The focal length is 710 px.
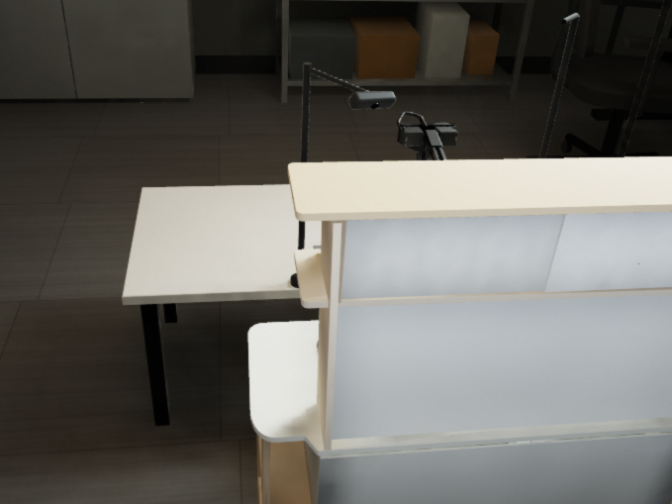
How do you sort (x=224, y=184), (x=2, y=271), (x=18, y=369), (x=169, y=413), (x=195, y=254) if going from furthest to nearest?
1. (x=224, y=184)
2. (x=2, y=271)
3. (x=18, y=369)
4. (x=169, y=413)
5. (x=195, y=254)

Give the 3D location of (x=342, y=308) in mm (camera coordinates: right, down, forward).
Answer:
(9, 73, 911)

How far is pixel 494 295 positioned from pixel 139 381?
1252 millimetres

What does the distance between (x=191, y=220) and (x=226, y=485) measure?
64.4 cm

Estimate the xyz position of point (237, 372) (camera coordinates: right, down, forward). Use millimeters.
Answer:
(-272, 332, 1935)

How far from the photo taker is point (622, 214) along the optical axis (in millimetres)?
872

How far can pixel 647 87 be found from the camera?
95.89 inches

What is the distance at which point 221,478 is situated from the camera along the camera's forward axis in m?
1.642

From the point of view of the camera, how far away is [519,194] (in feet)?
2.825

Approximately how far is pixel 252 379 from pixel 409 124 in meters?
0.579

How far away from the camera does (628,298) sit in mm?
965

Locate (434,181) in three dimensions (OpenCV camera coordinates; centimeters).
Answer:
(12.3, -8.7, 87.8)

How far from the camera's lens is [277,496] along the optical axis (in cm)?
117.6

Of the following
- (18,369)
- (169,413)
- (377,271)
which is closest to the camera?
(377,271)

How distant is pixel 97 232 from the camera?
2481 mm

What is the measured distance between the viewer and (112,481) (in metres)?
1.617

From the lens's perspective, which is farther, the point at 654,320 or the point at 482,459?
the point at 482,459

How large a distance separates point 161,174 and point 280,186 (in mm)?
1085

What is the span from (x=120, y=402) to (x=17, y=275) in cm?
70.2

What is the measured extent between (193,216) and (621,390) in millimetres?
1107

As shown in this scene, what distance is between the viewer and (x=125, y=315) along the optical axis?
2111 millimetres

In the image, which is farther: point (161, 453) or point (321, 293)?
point (161, 453)
